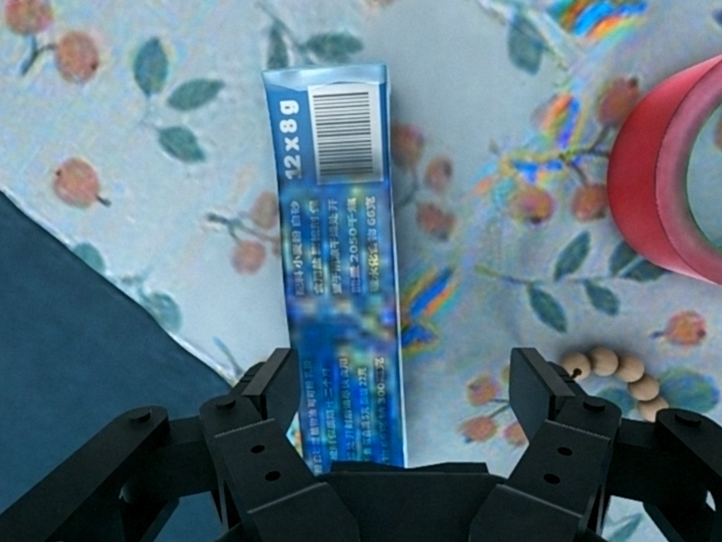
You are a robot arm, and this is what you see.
Between the blue cookie box at [322, 148] and the wooden bead bracelet at [572, 362], which is nearer the lens? Reply in plain English.
Answer: Between the wooden bead bracelet at [572, 362] and the blue cookie box at [322, 148], the lens is nearest to the blue cookie box.
What distance separates the surface at [71, 188] from the camera? Reply in plain English.
Answer: The image puts the surface at [71, 188] at a depth of 23.6 cm.
The surface at [70, 465] further away than the surface at [84, 383]?
Answer: No
Could you tell me how far apart the wooden bead bracelet at [572, 362] and the blue cookie box at [322, 148] really are? Reply in plain English.
Answer: Between the wooden bead bracelet at [572, 362] and the blue cookie box at [322, 148], the distance is 16.6 cm.
Is the surface at [658, 21] more than 30 cm from where the picture was taken?
Answer: No
What's the depth of the surface at [43, 224] in this frame? Reply in plain English.
Answer: The distance between the camera and the surface at [43, 224] comes out to 24.1 cm.
